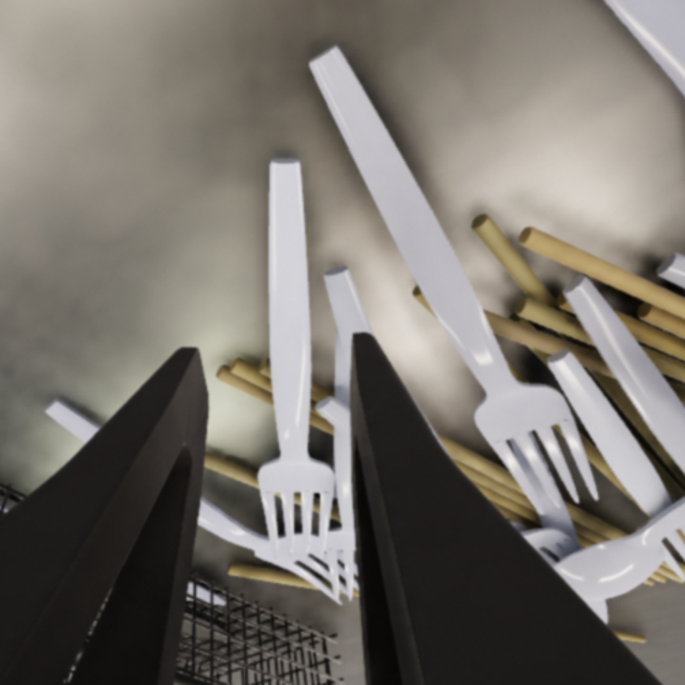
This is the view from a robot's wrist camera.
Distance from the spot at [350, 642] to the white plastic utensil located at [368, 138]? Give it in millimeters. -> 287
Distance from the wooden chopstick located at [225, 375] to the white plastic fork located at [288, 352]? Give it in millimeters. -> 25
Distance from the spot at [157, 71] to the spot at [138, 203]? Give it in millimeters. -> 31
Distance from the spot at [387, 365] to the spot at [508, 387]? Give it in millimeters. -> 83
